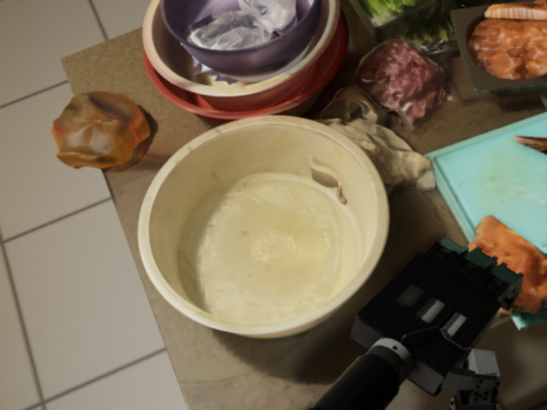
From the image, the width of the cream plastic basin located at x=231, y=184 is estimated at 34.0 cm.
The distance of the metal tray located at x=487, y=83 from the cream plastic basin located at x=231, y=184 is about 42.4 cm.
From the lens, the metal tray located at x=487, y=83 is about 113.1 cm away.
